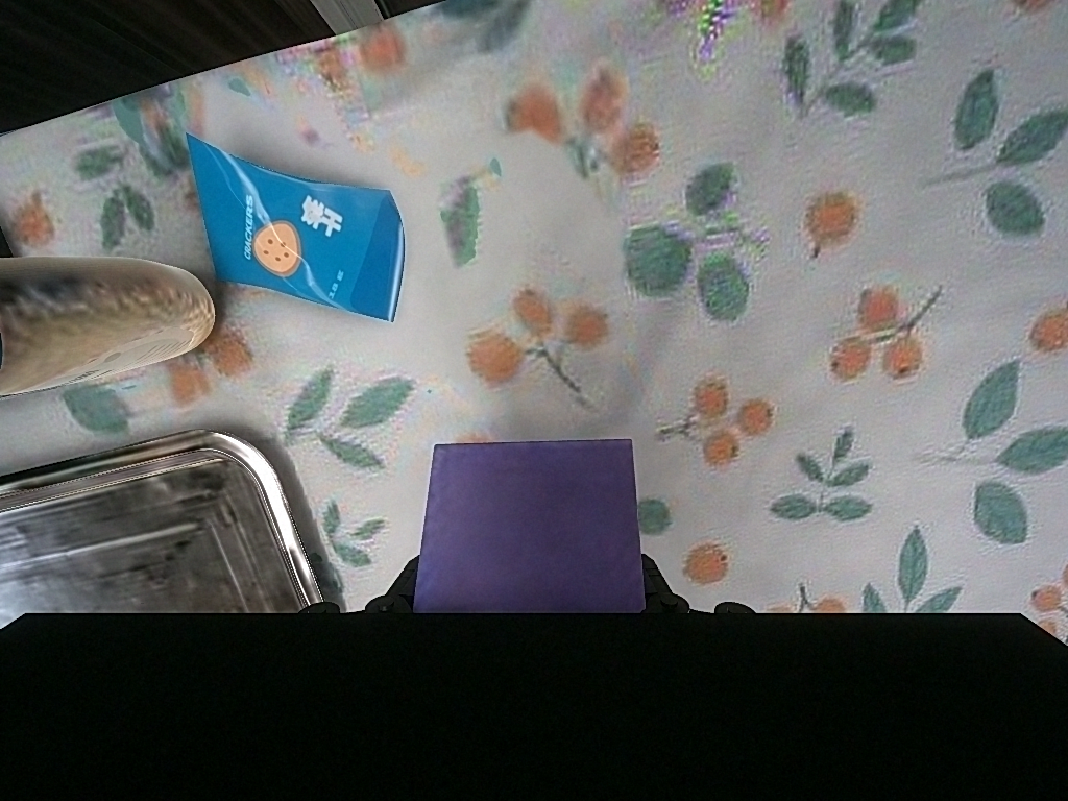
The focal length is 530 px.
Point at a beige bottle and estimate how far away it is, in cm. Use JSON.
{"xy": [41, 350], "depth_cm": 17.3}
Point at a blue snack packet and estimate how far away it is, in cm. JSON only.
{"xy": [336, 251], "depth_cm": 24.8}
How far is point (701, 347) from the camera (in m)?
0.274
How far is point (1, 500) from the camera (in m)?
0.276
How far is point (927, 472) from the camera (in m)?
0.291
